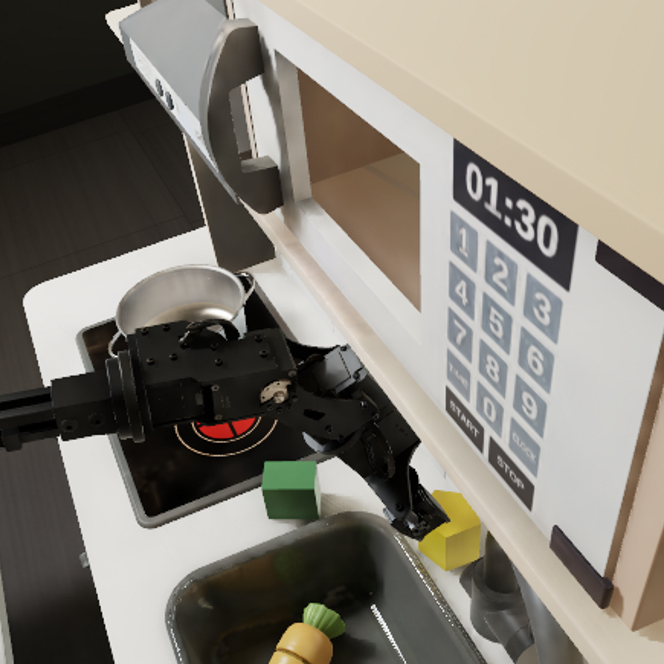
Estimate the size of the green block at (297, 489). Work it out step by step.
Actual size ≈ 4.4 cm
Edges: (261, 489), (320, 489)
Size in the image = 320 - 261 = 59 px
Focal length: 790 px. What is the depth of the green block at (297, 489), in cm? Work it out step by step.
Distance from the camera = focal length · actual size / size in the image = 790 · 4.4 / 59 = 58.9 cm
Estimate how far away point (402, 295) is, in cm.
31.8
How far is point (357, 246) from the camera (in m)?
0.35
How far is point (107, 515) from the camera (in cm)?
63.8
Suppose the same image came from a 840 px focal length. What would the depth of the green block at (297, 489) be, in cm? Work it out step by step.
Distance from the camera = focal length · actual size / size in the image = 840 · 4.4 / 59 = 62.6 cm
